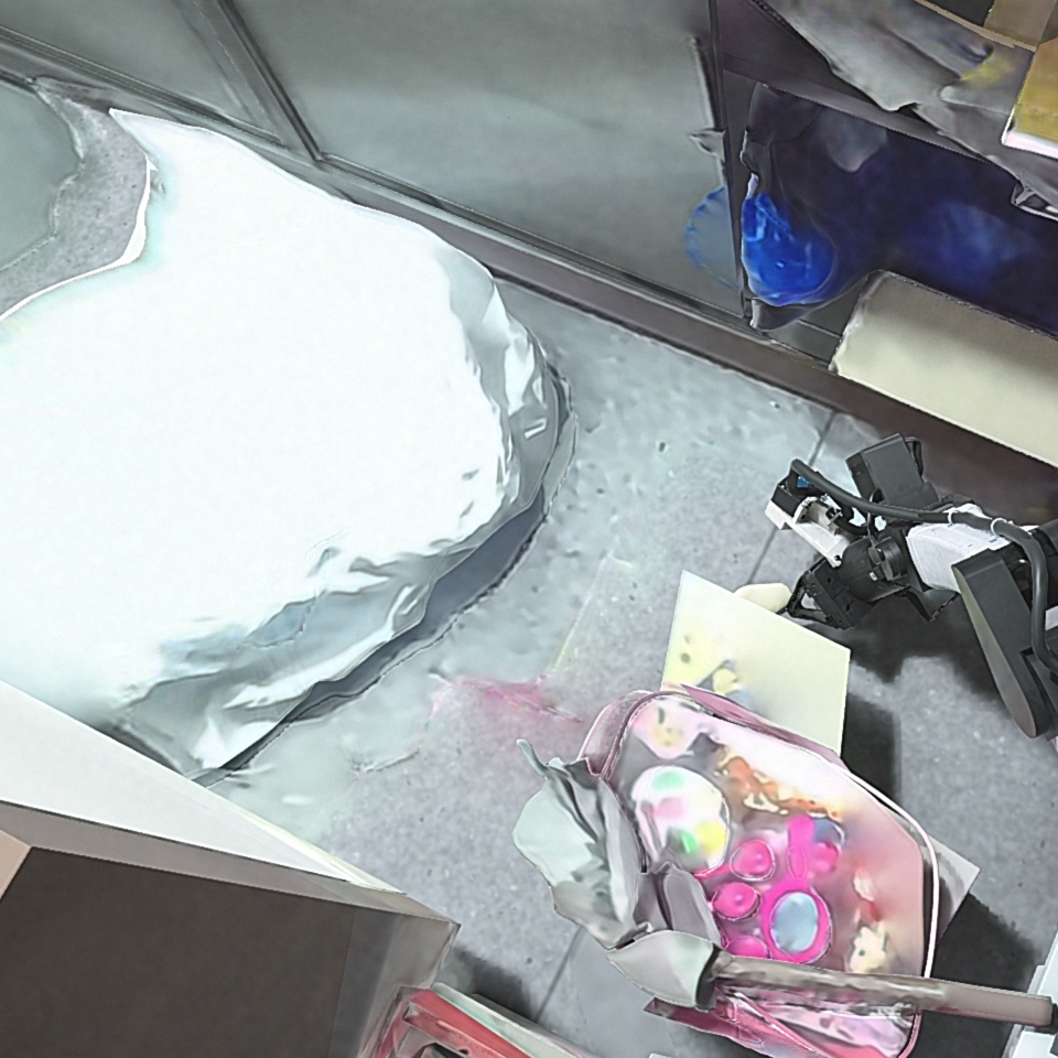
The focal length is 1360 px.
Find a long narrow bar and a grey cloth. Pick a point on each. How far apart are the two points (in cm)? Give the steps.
Long narrow bar: pixel (851, 991), depth ≈ 99.3 cm
Grey cloth: pixel (578, 828), depth ≈ 106.3 cm
Offset in the image plane ≈ 23.1 cm
Depth offset = 106.3 − 99.3 = 7.0 cm
Distance = √(offset in the image plane² + depth offset²) = √(23.1² + 7.0²) = 24.1 cm
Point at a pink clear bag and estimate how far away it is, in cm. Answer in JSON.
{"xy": [780, 882], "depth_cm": 106.0}
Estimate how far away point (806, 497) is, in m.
1.264
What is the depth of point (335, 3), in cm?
117.1
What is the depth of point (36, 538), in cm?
135.8
